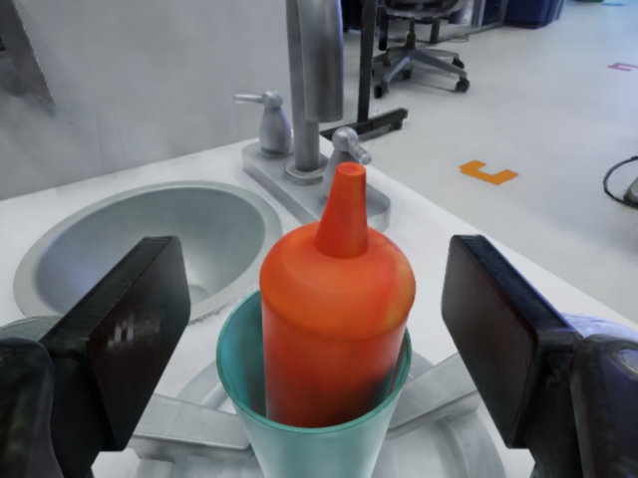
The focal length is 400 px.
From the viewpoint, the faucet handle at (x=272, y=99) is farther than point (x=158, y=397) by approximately 165 mm.
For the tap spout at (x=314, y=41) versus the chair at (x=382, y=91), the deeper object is the chair.
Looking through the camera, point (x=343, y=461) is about 95 mm away.
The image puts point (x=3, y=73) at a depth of 278 mm.
